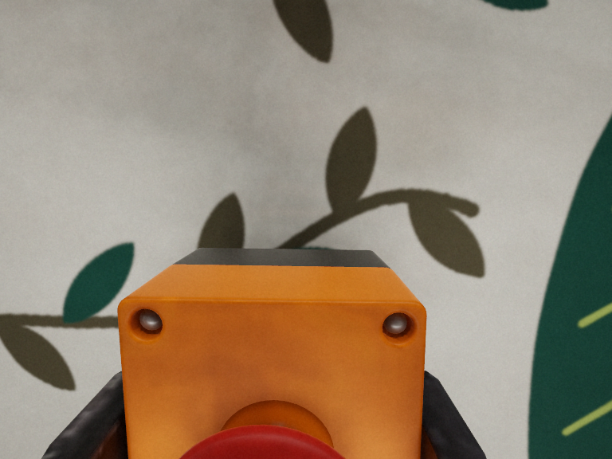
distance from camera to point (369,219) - 185 millimetres
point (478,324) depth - 192 millimetres
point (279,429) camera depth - 73 millimetres
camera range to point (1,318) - 194 millimetres
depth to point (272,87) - 177 millimetres
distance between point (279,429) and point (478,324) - 148 millimetres
